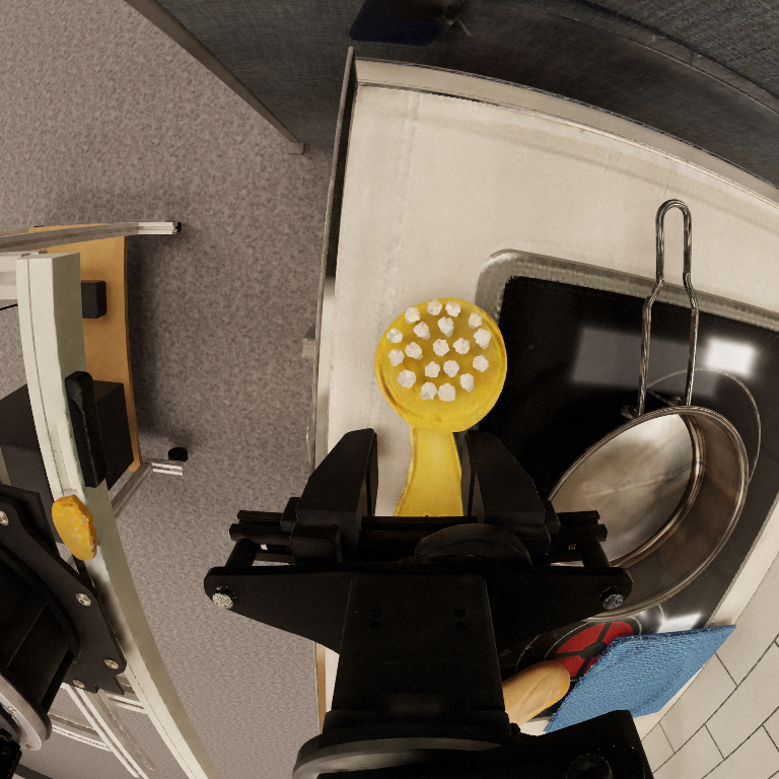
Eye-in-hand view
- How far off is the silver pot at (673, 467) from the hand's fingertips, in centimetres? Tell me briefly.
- From the end effector fingertips to the silver pot at (673, 467) it is 11.1 cm.
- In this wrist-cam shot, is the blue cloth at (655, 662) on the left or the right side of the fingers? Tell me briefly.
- To center on the blue cloth at (655, 662), the arm must translate right.
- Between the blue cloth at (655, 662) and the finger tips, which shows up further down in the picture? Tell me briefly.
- The blue cloth at (655, 662) is further down in the picture.
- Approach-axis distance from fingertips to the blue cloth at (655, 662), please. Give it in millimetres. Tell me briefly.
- The gripper's remaining advance to be level with the blue cloth at (655, 662) is 15 mm.
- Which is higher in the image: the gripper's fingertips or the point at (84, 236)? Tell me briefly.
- The point at (84, 236) is higher in the image.
